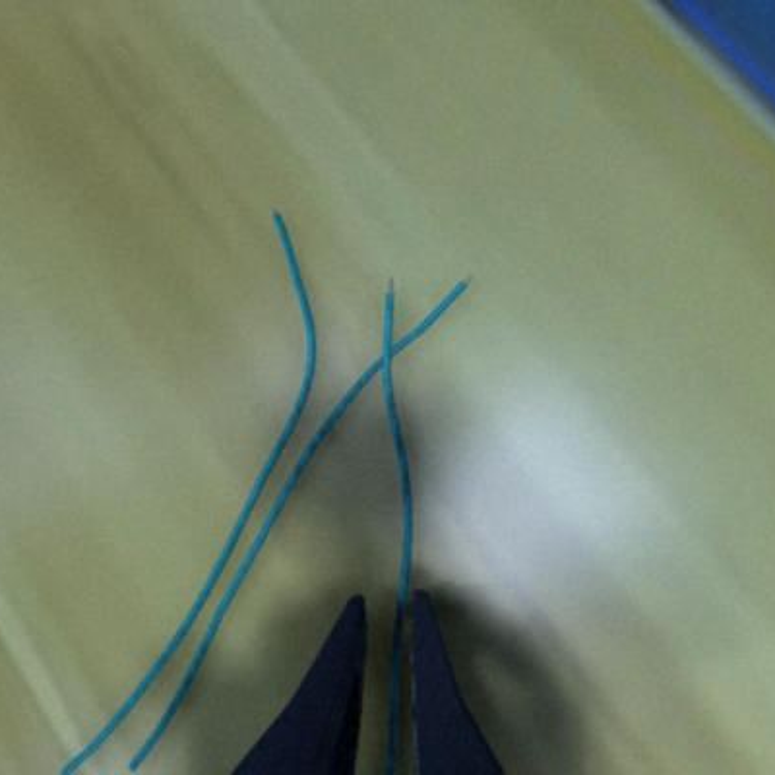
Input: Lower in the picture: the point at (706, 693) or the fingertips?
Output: the point at (706, 693)
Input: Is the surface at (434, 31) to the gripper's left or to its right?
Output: right
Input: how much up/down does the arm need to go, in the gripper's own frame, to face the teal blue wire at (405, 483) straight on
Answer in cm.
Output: up 2.0 cm
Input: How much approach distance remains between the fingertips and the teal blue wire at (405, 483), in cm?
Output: approximately 2.3 cm
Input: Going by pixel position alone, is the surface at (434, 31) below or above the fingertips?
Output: above
